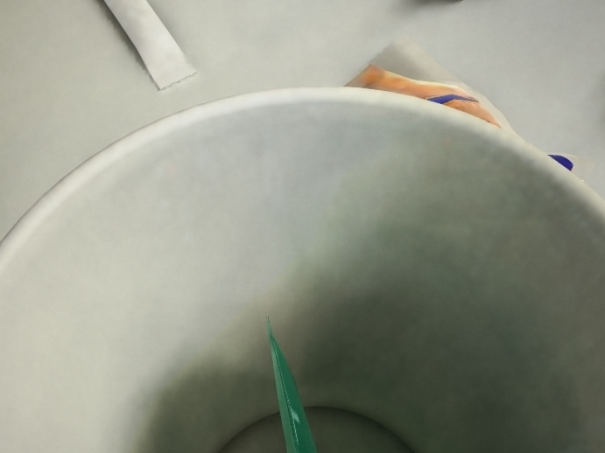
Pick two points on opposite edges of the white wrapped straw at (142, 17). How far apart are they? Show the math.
True span: about 1.4 cm
Edge pixels: (124, 30), (153, 10)
Span in pixels = sqrt((153 - 124)^2 + (30 - 10)^2) = 35 px
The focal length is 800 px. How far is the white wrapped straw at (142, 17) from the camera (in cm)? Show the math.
Depth = focal length * true span / span in pixels = 800 * 1.4 / 35 = 32.0 cm
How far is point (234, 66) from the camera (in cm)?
31.3
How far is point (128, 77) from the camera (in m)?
0.309
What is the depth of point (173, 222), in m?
0.119
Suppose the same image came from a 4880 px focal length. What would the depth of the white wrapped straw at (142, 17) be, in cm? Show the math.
Depth = focal length * true span / span in pixels = 4880 * 1.4 / 35 = 195.2 cm
